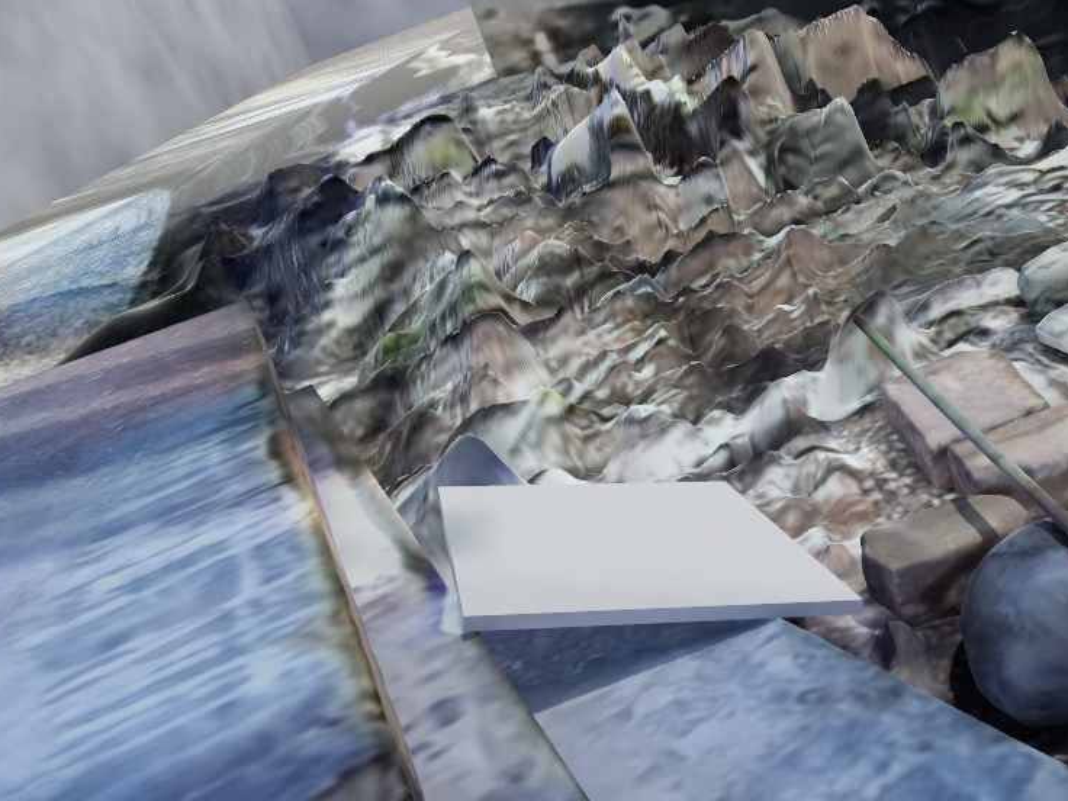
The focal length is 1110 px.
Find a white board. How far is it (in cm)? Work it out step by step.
Position in the image: (675, 578)
Edges: (449, 558), (808, 551)
Apparent span = √((808 - 449)² + (558 - 551)²) = 359 px
Real span ≈ 23.7 cm
Depth = focal length × real span / apparent span = 1110 × 23.7 / 359 = 73.3 cm
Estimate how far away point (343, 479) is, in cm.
89.3
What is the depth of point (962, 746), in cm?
51.6
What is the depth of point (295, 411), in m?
1.098
